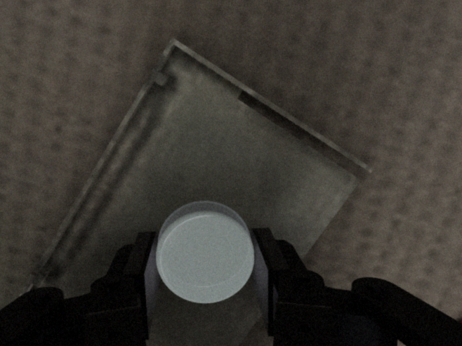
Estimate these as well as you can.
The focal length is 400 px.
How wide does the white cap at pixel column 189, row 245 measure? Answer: Probably around 3.6 cm.
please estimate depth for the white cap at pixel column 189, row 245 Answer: 14.5 cm, roughly.
